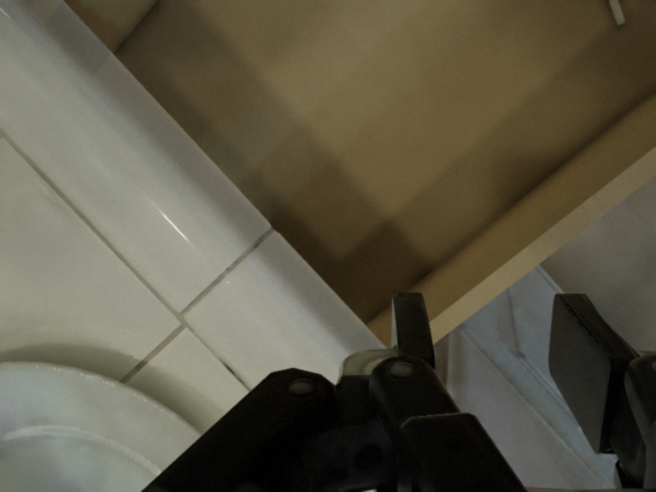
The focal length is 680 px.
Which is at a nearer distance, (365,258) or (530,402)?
(365,258)

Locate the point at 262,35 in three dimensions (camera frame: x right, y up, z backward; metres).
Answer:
(-0.043, 0.138, -0.442)

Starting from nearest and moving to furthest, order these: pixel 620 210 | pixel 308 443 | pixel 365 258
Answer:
pixel 308 443 → pixel 365 258 → pixel 620 210

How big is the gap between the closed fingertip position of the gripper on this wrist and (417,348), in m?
0.039

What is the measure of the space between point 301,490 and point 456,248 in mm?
350

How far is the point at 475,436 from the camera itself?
0.317 feet

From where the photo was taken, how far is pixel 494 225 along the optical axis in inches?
17.11

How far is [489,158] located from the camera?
0.435m

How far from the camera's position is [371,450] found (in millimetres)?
121

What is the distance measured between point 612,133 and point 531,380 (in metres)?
0.235

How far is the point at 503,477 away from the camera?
0.288 feet

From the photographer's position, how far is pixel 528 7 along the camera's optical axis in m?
0.407

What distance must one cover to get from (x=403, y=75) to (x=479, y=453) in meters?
0.366

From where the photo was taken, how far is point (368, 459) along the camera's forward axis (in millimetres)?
121

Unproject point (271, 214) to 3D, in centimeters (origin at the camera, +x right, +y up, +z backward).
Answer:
(-4.0, 2.2, -47.5)

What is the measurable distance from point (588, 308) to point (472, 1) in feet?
1.007

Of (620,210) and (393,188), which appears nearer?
(393,188)

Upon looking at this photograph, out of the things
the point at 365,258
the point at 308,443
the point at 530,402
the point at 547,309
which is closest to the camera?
the point at 308,443

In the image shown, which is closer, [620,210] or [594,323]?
[594,323]

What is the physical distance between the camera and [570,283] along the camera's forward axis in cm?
119.1

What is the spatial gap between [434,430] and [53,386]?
23.5cm

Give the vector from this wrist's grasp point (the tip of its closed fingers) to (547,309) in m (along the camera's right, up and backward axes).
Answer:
(0.238, -0.059, -0.681)

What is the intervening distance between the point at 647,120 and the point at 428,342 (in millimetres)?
288

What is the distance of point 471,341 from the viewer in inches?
20.17

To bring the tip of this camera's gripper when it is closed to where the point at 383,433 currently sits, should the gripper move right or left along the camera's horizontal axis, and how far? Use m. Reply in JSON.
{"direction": "left", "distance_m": 0.029}

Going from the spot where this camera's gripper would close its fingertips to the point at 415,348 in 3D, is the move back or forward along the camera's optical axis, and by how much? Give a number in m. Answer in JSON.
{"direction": "back", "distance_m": 0.033}

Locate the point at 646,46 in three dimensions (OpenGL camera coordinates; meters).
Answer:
(0.188, 0.118, -0.400)
